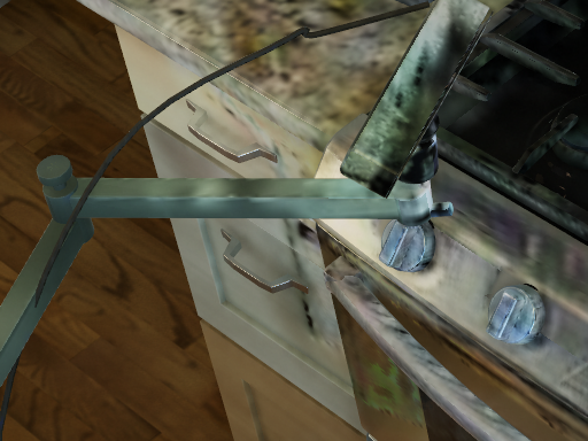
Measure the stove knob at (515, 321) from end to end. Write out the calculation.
Physical size ≈ 4.7 cm
Edges: (513, 344), (519, 285)
Size in pixels = sqrt((519 - 513)^2 + (344 - 285)^2) = 59 px
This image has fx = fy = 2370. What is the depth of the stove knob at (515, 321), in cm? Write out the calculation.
Distance from the camera = focal length * physical size / size in pixels = 2370 * 4.7 / 59 = 188.8 cm
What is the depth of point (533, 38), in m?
2.117
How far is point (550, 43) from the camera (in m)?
2.124
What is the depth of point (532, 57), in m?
2.034
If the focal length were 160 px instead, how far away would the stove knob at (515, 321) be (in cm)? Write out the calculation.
Distance from the camera = focal length * physical size / size in pixels = 160 * 4.7 / 59 = 12.7 cm
